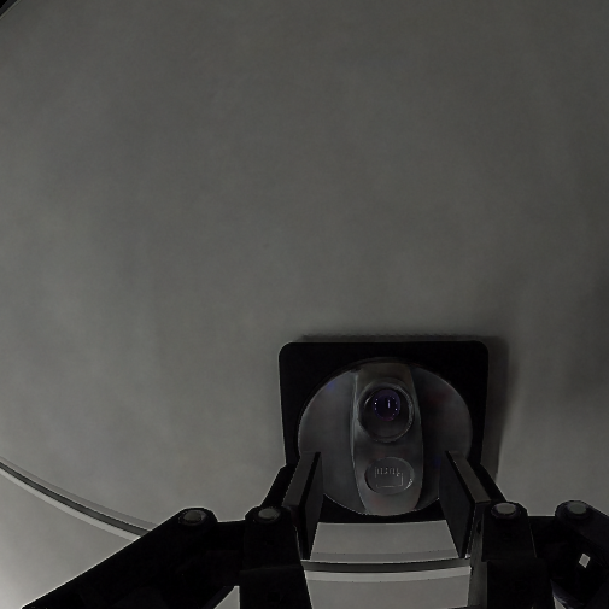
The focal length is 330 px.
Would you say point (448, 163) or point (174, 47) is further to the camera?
point (174, 47)

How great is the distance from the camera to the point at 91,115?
16.2cm

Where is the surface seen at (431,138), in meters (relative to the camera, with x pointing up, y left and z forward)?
(0.074, -0.052, 0.124)

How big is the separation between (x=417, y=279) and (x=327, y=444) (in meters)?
0.080

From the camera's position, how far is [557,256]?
11.3cm

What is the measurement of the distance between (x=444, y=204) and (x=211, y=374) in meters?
0.125

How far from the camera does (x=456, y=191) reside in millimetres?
122

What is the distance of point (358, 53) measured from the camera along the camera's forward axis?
130 millimetres

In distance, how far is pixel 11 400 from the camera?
182 mm

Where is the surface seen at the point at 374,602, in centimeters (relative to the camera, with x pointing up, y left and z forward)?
(-17.1, -3.0, 13.1)

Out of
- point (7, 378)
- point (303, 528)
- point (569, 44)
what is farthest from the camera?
point (7, 378)

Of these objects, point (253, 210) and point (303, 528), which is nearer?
point (303, 528)

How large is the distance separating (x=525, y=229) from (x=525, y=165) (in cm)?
3.1

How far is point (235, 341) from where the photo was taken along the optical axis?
0.464 feet

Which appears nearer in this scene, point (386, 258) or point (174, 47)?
point (386, 258)

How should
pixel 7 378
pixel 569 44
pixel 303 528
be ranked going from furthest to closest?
pixel 7 378, pixel 569 44, pixel 303 528

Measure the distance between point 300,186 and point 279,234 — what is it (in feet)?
0.074

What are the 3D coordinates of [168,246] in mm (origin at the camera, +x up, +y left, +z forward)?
(27, 66, 148)

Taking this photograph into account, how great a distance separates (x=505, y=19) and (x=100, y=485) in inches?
14.61

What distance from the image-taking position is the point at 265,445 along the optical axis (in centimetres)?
14.0

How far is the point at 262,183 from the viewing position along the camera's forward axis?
13.9 cm

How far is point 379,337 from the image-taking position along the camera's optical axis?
0.425 ft

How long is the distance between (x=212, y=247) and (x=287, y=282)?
1.52 inches
